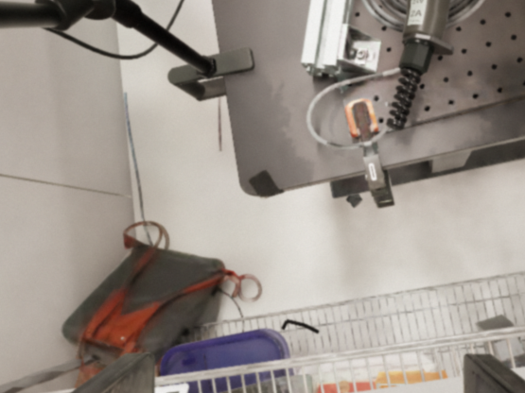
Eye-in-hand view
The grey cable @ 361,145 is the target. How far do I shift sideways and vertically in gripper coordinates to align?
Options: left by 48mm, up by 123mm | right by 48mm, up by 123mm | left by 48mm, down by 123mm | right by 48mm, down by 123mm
right by 48mm, up by 123mm
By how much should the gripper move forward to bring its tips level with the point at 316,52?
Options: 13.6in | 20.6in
13.6in
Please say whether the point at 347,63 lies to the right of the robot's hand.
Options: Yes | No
Yes
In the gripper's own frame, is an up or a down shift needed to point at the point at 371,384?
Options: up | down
down
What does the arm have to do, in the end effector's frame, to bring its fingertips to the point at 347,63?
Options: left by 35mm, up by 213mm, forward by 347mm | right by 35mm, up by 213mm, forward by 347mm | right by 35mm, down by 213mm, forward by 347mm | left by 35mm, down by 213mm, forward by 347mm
right by 35mm, up by 213mm, forward by 347mm
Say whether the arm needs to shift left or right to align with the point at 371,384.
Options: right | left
right
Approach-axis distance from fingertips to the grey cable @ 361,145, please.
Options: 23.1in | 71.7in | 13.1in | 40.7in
13.1in
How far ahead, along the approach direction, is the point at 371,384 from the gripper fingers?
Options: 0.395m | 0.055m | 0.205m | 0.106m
0.395m
